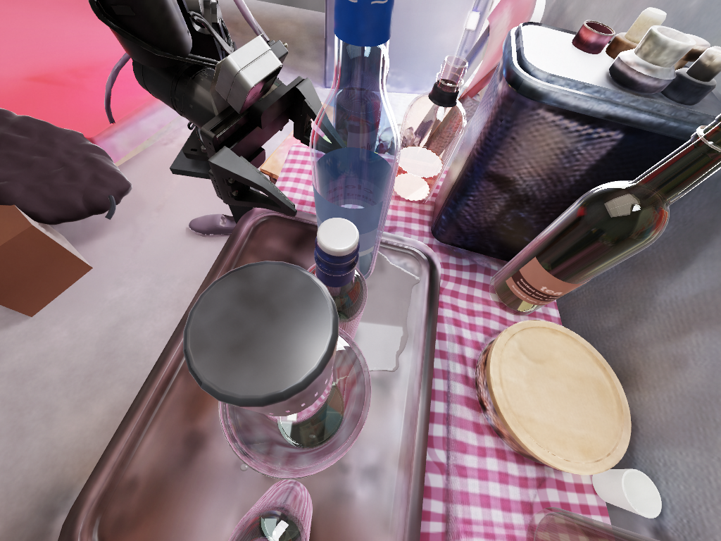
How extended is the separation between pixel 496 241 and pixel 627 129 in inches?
7.39

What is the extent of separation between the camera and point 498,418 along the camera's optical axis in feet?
0.99

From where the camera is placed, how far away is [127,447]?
267mm

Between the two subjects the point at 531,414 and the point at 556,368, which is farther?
the point at 556,368

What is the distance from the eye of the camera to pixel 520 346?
1.076 feet

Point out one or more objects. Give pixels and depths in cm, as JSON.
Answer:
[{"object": "small white cup", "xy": [608, 484], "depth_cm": 28.9}, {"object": "dark red cap", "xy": [601, 34], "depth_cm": 26.0}, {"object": "glass bottle", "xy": [416, 182], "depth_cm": 43.9}]

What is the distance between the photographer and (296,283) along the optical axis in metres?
0.06

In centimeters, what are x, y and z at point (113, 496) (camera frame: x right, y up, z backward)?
(-22.2, -20.2, -25.1)

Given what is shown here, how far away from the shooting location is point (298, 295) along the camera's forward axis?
2.38 inches

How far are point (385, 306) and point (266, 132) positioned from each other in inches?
9.77

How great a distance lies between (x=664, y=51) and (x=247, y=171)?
35.1 centimetres

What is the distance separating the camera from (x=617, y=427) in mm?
296

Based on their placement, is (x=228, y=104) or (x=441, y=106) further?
(x=441, y=106)

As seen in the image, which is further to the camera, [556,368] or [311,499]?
[556,368]

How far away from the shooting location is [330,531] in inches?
10.10

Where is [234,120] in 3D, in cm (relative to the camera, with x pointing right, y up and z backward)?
(-11.7, 14.0, -26.0)

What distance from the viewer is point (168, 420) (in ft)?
0.93

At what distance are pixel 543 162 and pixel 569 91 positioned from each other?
72mm
